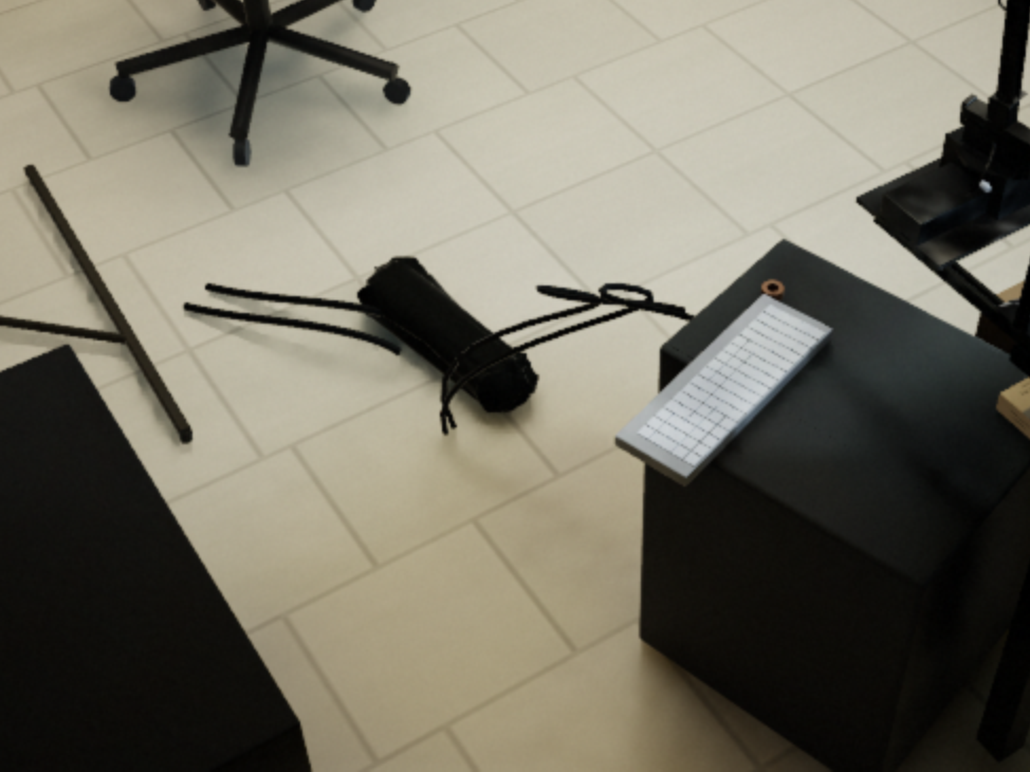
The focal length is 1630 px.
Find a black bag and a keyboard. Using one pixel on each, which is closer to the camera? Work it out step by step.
Black bag: pixel (432, 335), depth ~ 287.6 cm
Keyboard: pixel (753, 356), depth ~ 220.6 cm
Comparison: 220.6 < 287.6
Closer to the camera: keyboard
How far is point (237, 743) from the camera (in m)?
2.012
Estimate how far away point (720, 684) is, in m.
2.422
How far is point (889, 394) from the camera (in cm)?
218.4
